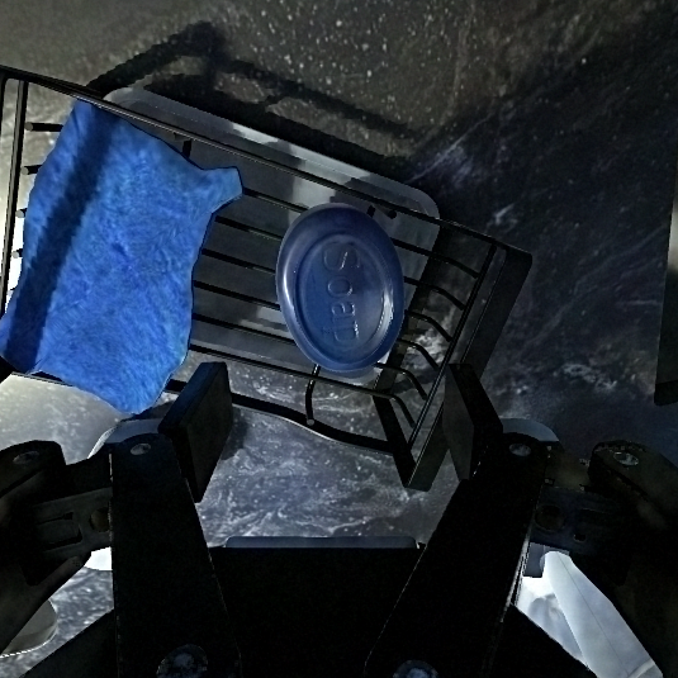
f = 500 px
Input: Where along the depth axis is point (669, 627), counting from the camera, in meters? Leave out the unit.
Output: 0.077
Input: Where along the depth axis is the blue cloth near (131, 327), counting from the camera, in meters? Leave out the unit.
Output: 0.194
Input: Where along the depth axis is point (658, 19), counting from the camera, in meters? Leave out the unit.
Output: 0.238
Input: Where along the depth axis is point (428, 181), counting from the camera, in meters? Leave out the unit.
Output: 0.255
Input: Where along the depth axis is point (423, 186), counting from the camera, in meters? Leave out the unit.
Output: 0.255
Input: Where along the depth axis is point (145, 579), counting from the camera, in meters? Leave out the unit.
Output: 0.062
